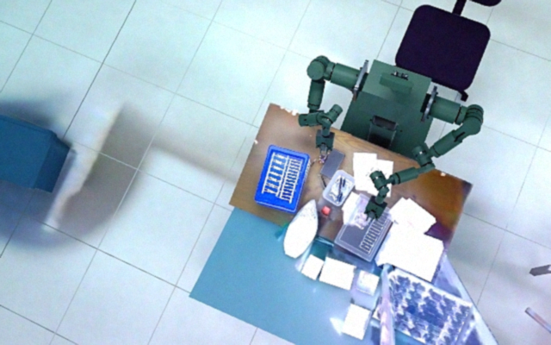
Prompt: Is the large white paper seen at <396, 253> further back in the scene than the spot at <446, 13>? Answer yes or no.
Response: no

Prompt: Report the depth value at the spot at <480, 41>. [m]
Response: 3.87 m

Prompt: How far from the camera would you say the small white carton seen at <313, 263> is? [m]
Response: 3.28 m

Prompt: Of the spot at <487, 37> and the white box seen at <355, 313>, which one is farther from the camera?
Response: the spot at <487, 37>

